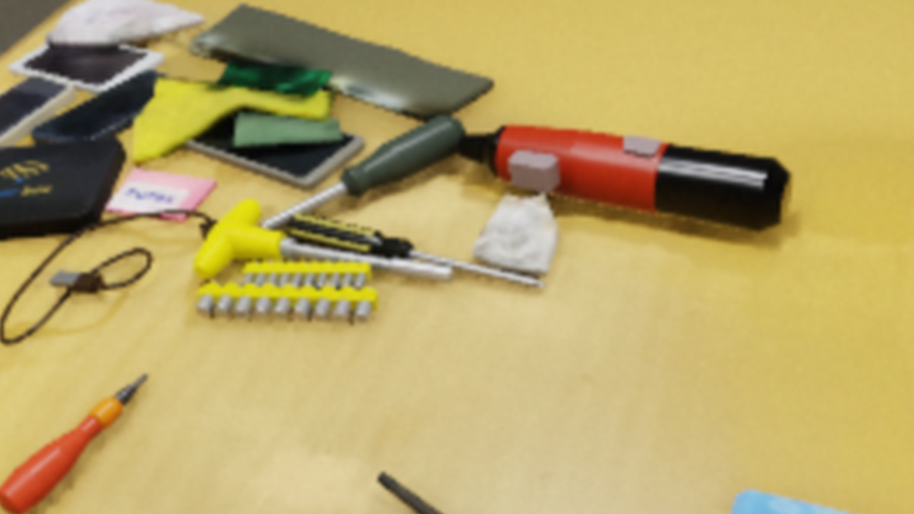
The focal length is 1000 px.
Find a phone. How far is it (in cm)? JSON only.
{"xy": [295, 162], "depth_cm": 72.1}
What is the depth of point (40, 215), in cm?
70.5
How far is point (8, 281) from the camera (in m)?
0.678
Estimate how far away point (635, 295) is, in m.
0.573
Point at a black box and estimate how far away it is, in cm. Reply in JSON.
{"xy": [1, 190], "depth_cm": 73.9}
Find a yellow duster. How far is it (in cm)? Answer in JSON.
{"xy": [173, 96], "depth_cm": 81.4}
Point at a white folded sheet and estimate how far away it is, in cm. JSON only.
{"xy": [117, 15], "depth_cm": 95.0}
